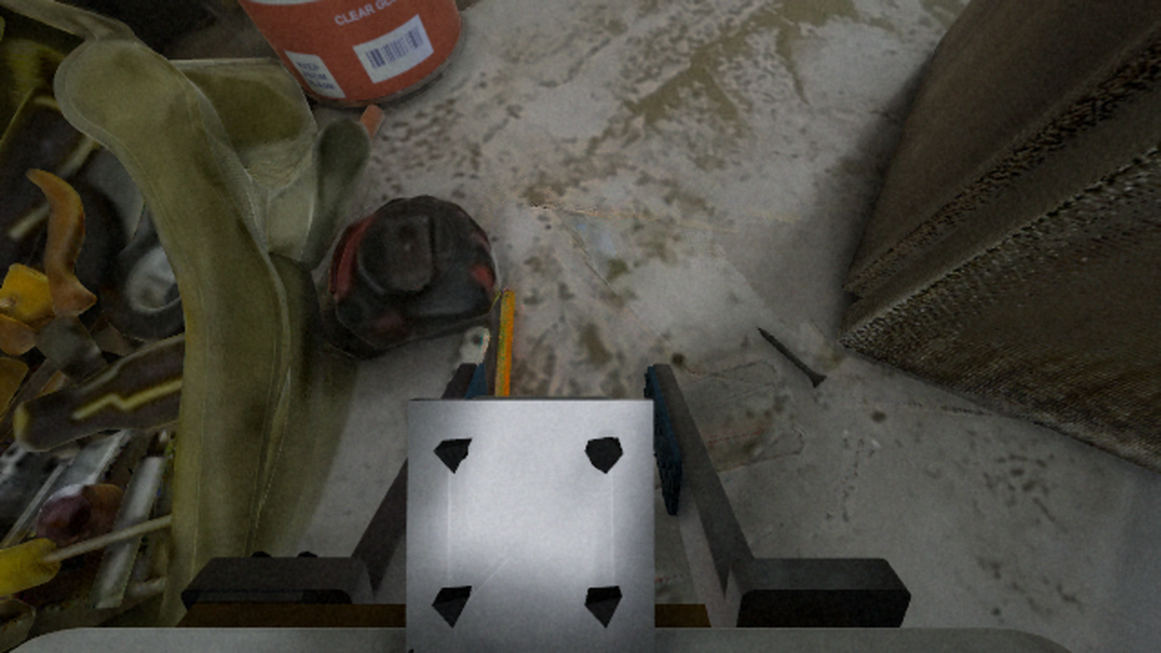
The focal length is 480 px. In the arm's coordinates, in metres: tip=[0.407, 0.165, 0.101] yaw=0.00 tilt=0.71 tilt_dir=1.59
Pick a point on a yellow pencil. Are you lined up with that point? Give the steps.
Yellow pencil: pixel (507, 327)
Spot straight below the gripper: (570, 409)
Offset right in the image ~ -0.031 m
Offset up in the image ~ 0.038 m
Image right, in the arm's axes = (cos(yaw), sin(yaw)) = (cos(0.00), sin(0.00)) = (1.000, 0.000)
Image up, in the arm's axes = (-sin(yaw), cos(yaw)) = (0.000, 1.000)
Move = offset right * image right + offset up * image up = -0.031 * (1.000, 0.000) + 0.038 * (0.000, 1.000) = (-0.031, 0.038) m
Target = tip + move = (0.407, 0.165) + (-0.031, 0.038) = (0.376, 0.203) m
Distance to move = sqrt((-0.031)**2 + 0.038**2) = 0.049 m
Lined up (within 0.02 m)? 0.049 >= 0.02, so no
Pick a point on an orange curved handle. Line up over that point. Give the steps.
Orange curved handle: pixel (68, 296)
Spot straight below the gripper: (570, 409)
Offset right in the image ~ -0.195 m
Offset up in the image ~ 0.037 m
Image right, in the arm's axes = (cos(yaw), sin(yaw)) = (cos(0.00), sin(0.00)) = (1.000, 0.000)
Image up, in the arm's axes = (-sin(yaw), cos(yaw)) = (0.000, 1.000)
Move = offset right * image right + offset up * image up = -0.195 * (1.000, 0.000) + 0.037 * (0.000, 1.000) = (-0.195, 0.037) m
Target = tip + move = (0.407, 0.165) + (-0.195, 0.037) = (0.212, 0.202) m
Distance to move = sqrt((-0.195)**2 + 0.037**2) = 0.198 m
Lined up already (within 0.02 m)? 0.198 >= 0.02, so no
